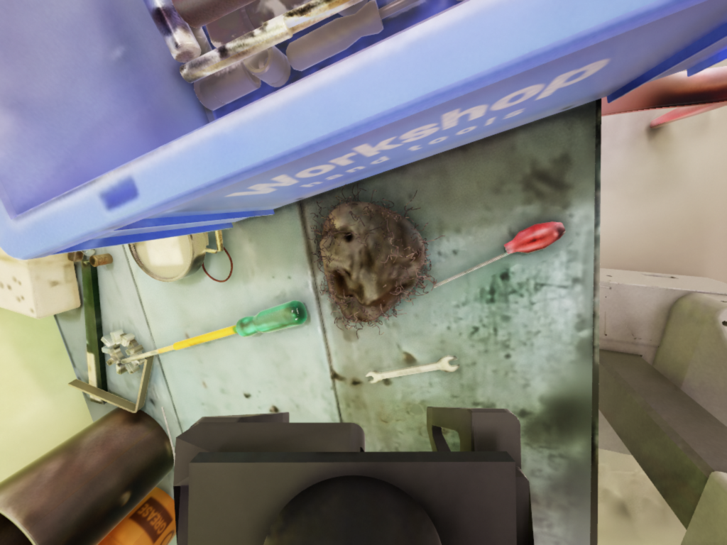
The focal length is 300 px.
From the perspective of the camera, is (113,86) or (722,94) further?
(722,94)

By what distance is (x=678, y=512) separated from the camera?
495 millimetres

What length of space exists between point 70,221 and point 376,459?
0.154m

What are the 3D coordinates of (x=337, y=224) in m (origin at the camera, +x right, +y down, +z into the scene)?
(-0.020, -0.038, 0.237)

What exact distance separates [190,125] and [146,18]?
79 millimetres

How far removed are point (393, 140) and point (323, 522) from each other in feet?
0.478

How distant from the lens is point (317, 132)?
9.2 cm

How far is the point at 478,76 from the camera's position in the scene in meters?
0.079

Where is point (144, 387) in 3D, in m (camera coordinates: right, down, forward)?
(-0.279, 0.147, 0.384)

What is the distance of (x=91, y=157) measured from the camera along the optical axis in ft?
0.567

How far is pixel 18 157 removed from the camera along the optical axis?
0.142 metres

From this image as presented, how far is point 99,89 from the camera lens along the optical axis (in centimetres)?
18.6

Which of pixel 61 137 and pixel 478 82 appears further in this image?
pixel 61 137

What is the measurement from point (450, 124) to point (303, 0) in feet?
0.520

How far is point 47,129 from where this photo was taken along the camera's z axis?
156 millimetres

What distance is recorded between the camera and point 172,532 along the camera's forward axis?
1.384 ft

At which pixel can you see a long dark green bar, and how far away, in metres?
(99,378), 0.401 metres

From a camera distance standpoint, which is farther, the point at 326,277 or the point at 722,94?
the point at 722,94
